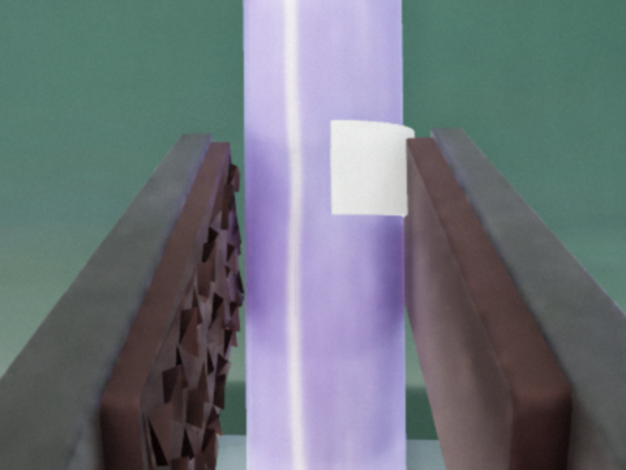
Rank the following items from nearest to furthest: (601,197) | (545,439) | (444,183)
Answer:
1. (545,439)
2. (444,183)
3. (601,197)

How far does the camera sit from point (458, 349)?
0.199ft

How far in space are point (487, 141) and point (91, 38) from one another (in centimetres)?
7.5

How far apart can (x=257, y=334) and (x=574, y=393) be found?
53 mm

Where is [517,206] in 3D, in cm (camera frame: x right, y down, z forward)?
(1.7, -0.2, 6.9)

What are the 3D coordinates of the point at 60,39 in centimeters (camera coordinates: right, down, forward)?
(-4.7, -3.6, 15.9)

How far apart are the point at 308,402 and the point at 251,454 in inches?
0.42

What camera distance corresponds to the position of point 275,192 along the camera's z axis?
9.0cm

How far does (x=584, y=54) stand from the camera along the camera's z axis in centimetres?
15.3

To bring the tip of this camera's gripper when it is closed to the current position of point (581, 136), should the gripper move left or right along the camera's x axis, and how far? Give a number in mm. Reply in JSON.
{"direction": "right", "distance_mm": 47}

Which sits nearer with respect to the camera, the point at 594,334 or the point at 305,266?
the point at 594,334

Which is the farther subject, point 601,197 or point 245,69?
point 601,197

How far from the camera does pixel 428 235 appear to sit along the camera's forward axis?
7.6cm

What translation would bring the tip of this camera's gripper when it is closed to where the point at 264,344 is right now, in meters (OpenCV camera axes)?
(-0.006, 0.013, -0.006)

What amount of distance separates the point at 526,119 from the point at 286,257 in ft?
0.260

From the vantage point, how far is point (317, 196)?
8.9cm

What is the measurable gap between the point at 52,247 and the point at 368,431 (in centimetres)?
9.0

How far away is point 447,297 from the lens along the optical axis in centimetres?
6.5

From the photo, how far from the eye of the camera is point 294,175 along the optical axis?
89 mm

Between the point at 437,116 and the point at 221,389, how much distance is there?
0.306 feet

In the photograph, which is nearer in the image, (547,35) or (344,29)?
(344,29)

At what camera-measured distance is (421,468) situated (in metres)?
0.136

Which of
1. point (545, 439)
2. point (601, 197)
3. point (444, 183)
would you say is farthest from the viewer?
point (601, 197)

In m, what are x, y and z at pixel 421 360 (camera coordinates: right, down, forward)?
(0.011, 0.012, 0.083)

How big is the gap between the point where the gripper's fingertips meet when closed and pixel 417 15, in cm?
7.1

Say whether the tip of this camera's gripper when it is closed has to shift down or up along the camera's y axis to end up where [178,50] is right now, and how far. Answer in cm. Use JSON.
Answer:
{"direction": "up", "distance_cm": 3.2}

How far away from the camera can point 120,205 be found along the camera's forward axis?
0.158 meters
